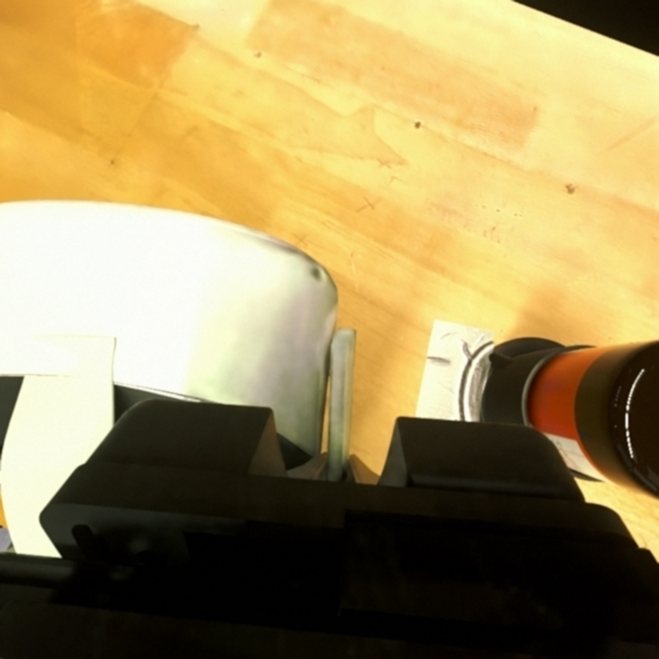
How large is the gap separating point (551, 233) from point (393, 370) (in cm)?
17.2

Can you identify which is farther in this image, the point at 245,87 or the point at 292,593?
the point at 245,87

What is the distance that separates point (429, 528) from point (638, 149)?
0.408 metres

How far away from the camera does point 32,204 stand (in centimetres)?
13.0

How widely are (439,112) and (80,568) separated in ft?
1.230

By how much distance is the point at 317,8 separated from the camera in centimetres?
34.1

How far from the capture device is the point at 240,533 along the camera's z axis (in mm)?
36

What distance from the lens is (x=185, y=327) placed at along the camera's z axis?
12.3 cm

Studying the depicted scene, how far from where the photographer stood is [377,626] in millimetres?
31

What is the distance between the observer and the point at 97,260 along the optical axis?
125 millimetres

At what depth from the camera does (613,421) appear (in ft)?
0.504

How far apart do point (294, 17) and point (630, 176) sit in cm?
32.6

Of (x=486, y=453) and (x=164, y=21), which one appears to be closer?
(x=486, y=453)

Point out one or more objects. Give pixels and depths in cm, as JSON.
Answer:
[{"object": "black holder", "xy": [502, 379], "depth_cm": 25.6}]

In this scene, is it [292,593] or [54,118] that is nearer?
[292,593]

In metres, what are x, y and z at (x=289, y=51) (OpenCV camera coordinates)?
(-0.036, -0.253, 0.335)

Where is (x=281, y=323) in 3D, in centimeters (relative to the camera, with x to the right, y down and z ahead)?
(-1.7, -0.2, 13.4)

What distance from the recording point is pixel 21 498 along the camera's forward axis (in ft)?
0.370
